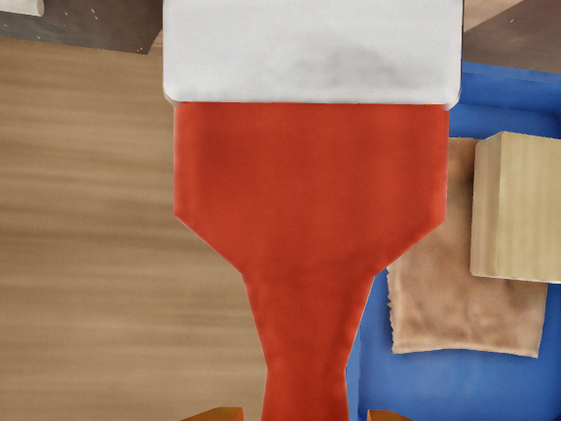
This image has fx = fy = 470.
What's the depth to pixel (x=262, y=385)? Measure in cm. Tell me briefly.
The camera depth at pixel (x=262, y=385) is 28.5 cm.
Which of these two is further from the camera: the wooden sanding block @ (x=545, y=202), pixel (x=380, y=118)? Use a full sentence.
Of the wooden sanding block @ (x=545, y=202) and pixel (x=380, y=118), the one farther from the camera is the wooden sanding block @ (x=545, y=202).
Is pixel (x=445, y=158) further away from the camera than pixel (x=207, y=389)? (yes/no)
no
